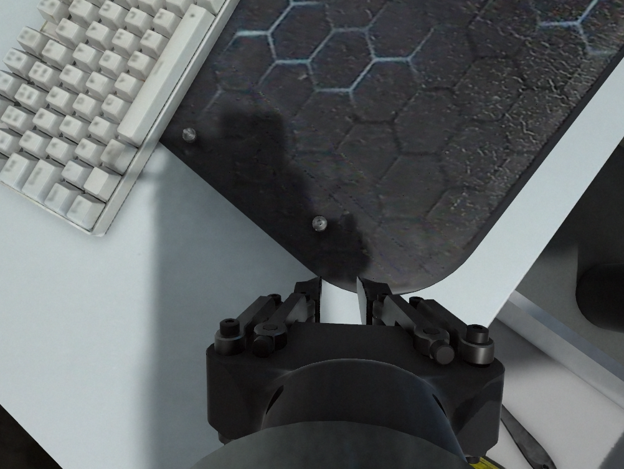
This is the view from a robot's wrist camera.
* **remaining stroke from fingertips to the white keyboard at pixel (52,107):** 6.2 cm
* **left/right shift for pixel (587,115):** 18.1 cm to the right
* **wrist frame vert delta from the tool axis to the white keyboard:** 11.2 cm up
